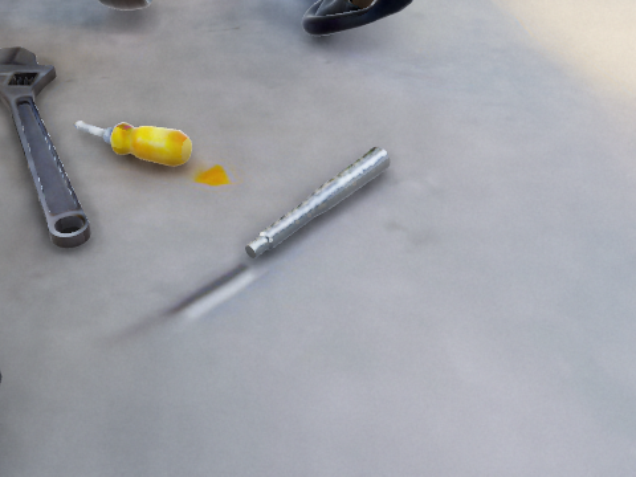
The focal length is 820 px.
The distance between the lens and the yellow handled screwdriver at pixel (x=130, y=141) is 0.55m.
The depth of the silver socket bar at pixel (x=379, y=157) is 0.54m.
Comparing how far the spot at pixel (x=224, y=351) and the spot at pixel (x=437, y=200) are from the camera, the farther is the spot at pixel (x=437, y=200).
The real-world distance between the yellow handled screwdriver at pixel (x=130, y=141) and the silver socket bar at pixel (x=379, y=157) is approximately 0.16m.
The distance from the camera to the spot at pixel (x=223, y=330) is 0.44m.
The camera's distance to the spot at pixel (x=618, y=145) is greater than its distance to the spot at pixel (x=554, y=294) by 0.12m.
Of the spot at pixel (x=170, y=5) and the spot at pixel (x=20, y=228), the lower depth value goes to the spot at pixel (x=20, y=228).
